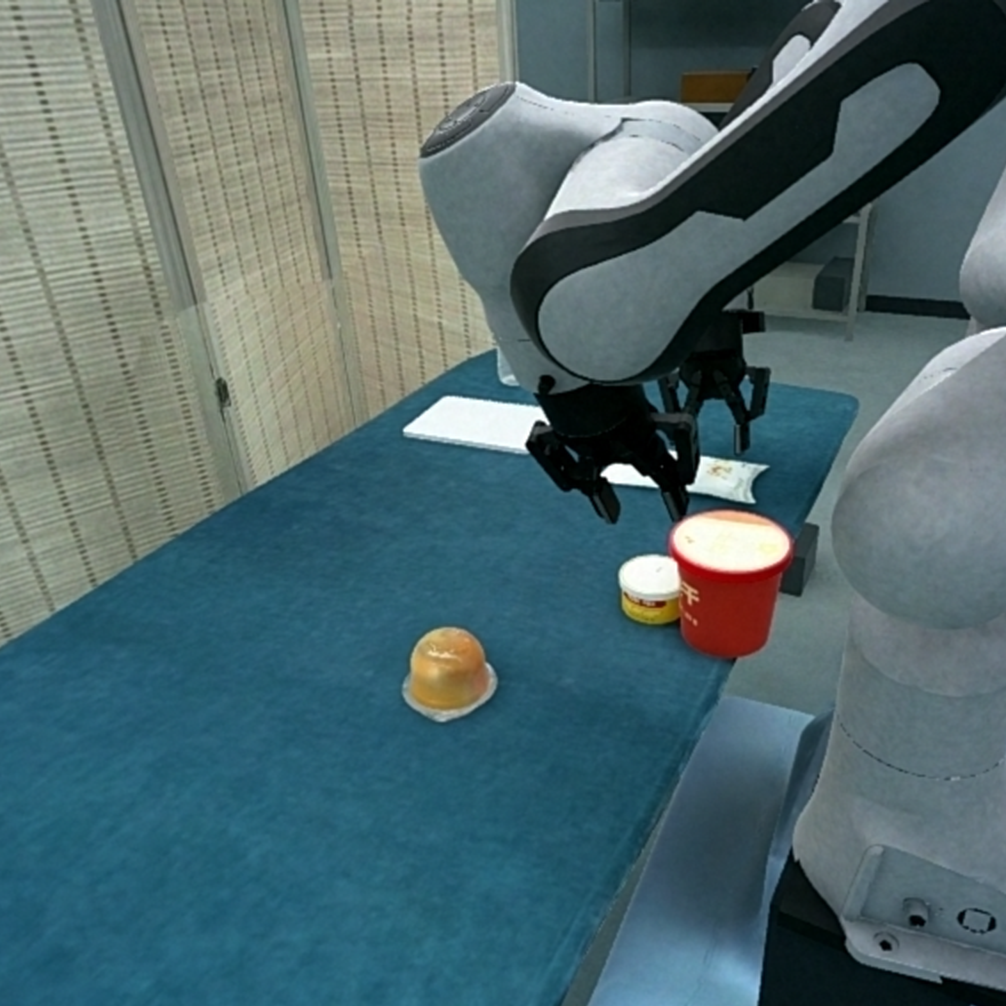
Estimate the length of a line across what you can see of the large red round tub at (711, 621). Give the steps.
Real size ≈ 9.1 cm
Edges: (680, 609), (772, 617)
Size in the image = √((772 - 680)² + (617 - 609)²) = 92 px
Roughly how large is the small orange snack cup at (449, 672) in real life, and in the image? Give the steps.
Real size ≈ 8.7 cm
Edges: (405, 696), (483, 654)
Size in the image = √((483 - 405)² + (696 - 654)²) = 89 px
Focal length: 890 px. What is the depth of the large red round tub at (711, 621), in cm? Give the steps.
Depth = focal length × real size / size in the image = 890 × 9.1 / 92 = 88.0 cm
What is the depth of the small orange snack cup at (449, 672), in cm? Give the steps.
Depth = focal length × real size / size in the image = 890 × 8.7 / 89 = 87.0 cm
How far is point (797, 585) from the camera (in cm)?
223.0
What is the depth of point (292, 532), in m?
1.133
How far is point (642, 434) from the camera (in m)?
0.647
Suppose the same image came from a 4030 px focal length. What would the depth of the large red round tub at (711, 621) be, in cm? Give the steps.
Depth = focal length × real size / size in the image = 4030 × 9.1 / 92 = 398.6 cm
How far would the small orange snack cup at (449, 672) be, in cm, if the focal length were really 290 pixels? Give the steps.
Depth = focal length × real size / size in the image = 290 × 8.7 / 89 = 28.3 cm
